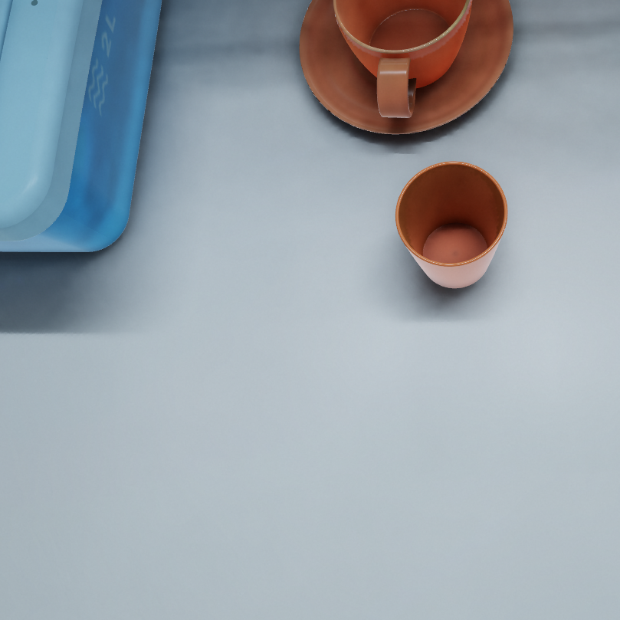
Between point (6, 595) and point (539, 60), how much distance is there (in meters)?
0.340

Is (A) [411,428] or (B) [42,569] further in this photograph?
(B) [42,569]

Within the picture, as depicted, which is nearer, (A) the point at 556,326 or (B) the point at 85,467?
(A) the point at 556,326

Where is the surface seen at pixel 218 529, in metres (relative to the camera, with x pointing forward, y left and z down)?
(0.322, 0.039, 0.094)

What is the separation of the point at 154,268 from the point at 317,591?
0.163 meters

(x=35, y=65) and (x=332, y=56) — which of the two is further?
(x=332, y=56)

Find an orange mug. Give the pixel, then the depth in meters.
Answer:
[395,26], 0.352 meters

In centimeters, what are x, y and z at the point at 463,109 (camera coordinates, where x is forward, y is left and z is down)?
(33.1, -6.8, -8.9)

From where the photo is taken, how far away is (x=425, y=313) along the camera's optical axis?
324mm

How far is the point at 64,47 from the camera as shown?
0.893 ft

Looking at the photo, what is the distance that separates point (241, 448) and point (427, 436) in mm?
81

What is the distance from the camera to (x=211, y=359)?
0.341 m

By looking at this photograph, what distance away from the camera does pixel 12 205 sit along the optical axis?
0.259 m

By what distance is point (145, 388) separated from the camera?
344 millimetres

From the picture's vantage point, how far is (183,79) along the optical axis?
37.8 centimetres

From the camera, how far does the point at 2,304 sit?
0.371m

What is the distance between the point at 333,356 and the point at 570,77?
0.165 m

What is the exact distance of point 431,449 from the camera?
0.310m
